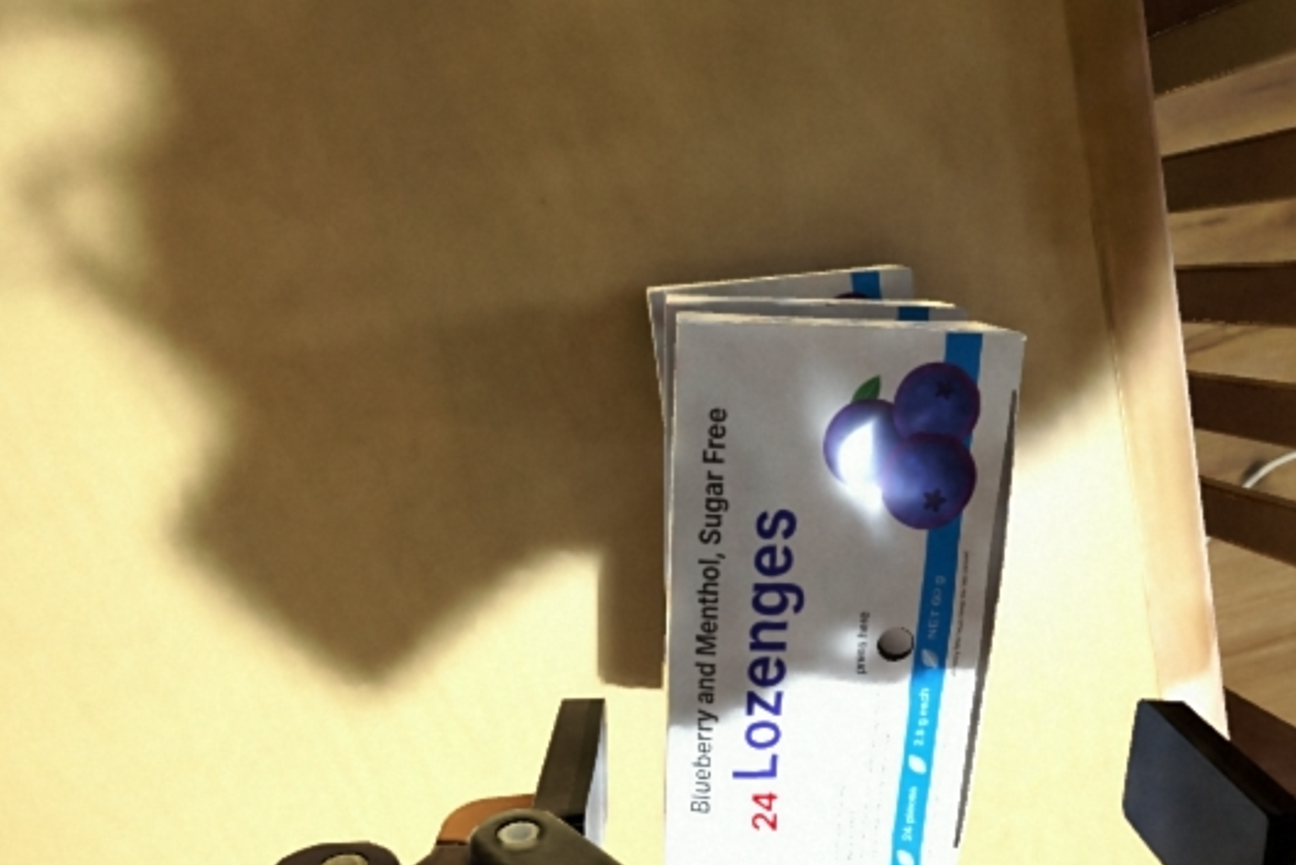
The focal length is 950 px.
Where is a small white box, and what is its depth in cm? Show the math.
Location: (814, 687)
Edge pixels: (666, 599), (996, 610)
Size in the image = √((996 − 666)² + (610 − 599)²) = 330 px
Physical size ≈ 6.9 cm
Depth = focal length × physical size / size in the image = 950 × 6.9 / 330 = 19.9 cm
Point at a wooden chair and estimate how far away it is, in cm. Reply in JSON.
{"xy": [1253, 162], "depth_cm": 34.3}
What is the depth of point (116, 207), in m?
0.250
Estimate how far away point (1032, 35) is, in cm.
24.2
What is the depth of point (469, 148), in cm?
24.7
